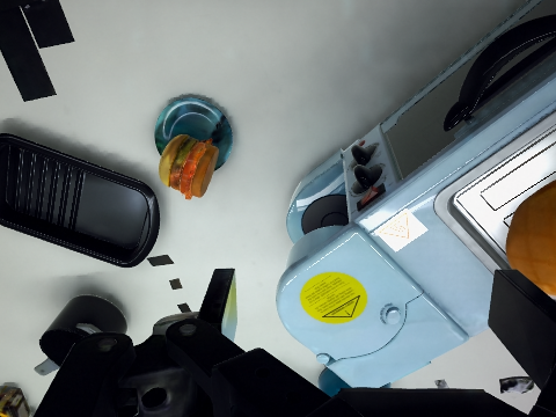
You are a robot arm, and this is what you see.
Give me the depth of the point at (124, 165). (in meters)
0.635 m
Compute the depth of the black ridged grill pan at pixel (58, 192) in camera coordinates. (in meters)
0.662 m
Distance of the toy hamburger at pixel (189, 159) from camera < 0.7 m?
Yes
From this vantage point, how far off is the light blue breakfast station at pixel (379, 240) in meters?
0.425 m
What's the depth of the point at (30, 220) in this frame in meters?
0.676 m
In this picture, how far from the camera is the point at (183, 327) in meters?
0.114 m
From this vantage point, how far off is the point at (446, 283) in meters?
0.442 m
